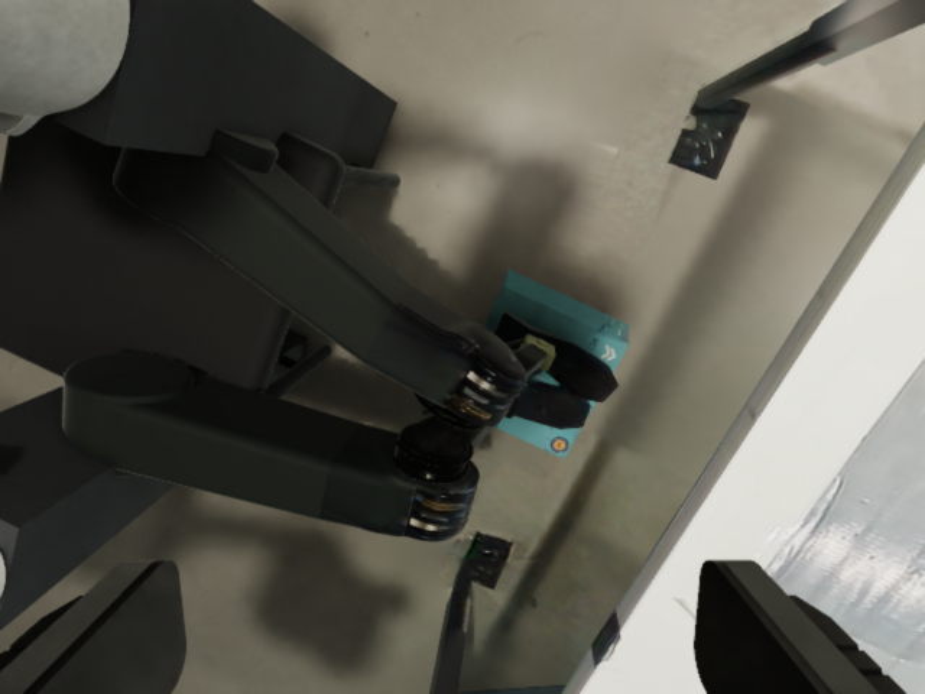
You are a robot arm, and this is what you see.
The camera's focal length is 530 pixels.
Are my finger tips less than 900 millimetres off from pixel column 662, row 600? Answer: Yes.
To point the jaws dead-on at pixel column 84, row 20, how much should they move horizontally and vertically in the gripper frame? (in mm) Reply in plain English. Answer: The offset is 229 millimetres left and 196 millimetres up.
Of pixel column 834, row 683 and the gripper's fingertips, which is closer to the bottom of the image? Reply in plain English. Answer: Pixel column 834, row 683 is closer to the bottom edge than the gripper's fingertips.
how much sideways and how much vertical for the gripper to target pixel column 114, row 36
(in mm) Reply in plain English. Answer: 223 millimetres left and 194 millimetres up to line up with pixel column 114, row 36.
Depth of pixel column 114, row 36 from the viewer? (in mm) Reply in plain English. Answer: Close to 346 millimetres.
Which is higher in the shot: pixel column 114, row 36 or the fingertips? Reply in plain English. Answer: Pixel column 114, row 36 is higher in the shot.
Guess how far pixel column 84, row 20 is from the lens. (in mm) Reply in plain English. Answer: Looks like 327 millimetres.
